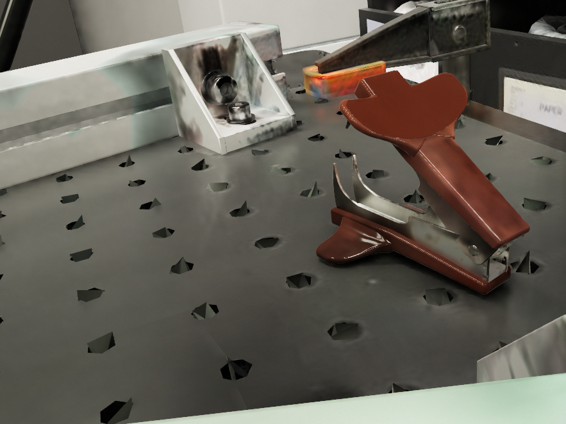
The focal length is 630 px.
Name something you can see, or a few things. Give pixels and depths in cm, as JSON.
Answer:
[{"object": "reddish-brown staple remover", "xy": [425, 116], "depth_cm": 15.1}]

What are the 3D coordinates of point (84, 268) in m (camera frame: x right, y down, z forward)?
(-0.058, 0.016, 0.185)

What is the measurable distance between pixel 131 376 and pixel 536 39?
35.43 inches

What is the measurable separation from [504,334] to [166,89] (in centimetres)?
20.8

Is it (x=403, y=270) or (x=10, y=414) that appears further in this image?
(x=403, y=270)

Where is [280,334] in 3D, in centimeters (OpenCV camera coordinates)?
(-0.1, 2.8, 14.3)

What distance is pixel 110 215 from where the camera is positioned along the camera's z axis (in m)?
0.218

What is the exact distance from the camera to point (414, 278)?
15.7 cm

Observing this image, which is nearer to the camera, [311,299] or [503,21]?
[311,299]

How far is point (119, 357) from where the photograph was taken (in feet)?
0.470

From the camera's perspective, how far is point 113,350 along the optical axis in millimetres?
146

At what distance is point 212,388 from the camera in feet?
0.424

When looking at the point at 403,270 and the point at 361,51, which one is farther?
the point at 361,51

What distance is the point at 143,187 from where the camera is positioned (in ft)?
0.782

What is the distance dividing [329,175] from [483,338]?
10.5 cm

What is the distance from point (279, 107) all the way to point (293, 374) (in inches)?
6.71

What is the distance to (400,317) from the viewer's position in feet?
0.469

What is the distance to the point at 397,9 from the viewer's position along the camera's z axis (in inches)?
50.29
